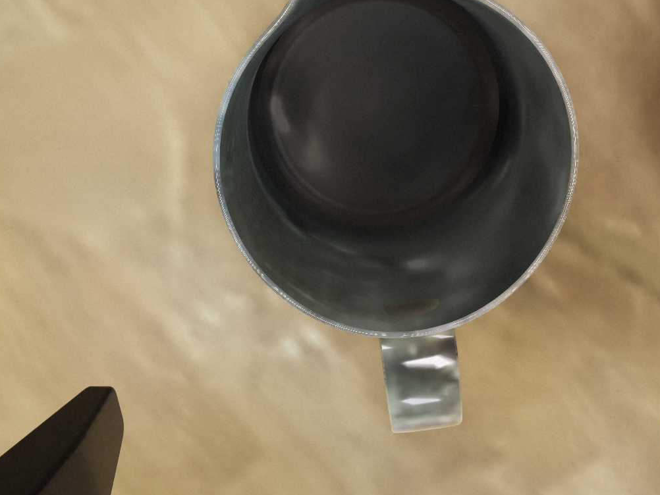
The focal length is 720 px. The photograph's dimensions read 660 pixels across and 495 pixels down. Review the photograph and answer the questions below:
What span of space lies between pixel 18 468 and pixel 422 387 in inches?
3.32

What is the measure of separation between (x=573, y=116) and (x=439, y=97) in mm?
85

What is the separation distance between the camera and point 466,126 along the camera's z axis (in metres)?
0.216

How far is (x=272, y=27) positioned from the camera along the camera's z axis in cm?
12.9

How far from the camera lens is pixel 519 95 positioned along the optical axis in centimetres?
17.8

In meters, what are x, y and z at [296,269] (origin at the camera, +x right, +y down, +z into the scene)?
(-0.008, 0.005, 0.161)

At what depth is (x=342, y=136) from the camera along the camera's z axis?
21.8 cm

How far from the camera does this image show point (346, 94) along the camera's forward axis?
0.214m

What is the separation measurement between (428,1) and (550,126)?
7.4 cm

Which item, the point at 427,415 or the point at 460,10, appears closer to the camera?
the point at 427,415

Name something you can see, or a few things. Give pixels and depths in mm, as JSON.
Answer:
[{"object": "metal pitcher", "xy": [324, 152], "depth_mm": 219}]

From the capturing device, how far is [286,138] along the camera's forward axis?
0.218 meters

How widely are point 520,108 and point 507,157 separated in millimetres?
17

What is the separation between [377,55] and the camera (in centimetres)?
21.0

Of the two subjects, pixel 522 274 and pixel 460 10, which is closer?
pixel 522 274

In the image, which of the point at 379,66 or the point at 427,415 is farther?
the point at 379,66

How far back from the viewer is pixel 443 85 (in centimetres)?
21.2

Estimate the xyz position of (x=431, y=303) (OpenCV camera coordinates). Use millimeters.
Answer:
(22, 12, 157)
